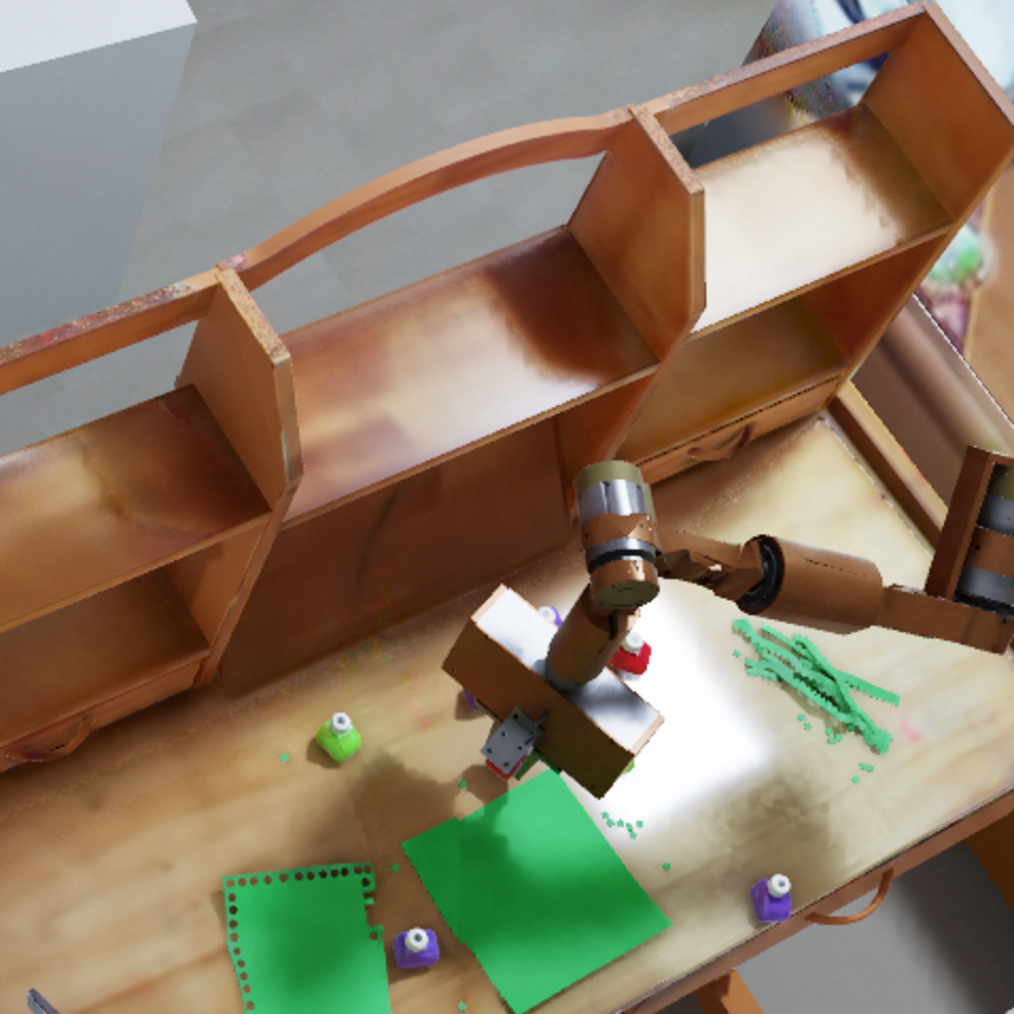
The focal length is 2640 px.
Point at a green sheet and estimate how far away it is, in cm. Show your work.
Position in the image: (497, 870)
Edges: (487, 804), (589, 973)
Size in pixels = sqrt((589 - 487)**2 + (973 - 804)**2) = 197 px
True size ~ 15.2 cm
Distance from the camera = focal length * true size / size in pixels = 2640 * 15.2 / 197 = 203.7 cm
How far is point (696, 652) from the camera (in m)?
2.184
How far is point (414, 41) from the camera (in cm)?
352.4
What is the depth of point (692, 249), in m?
1.929
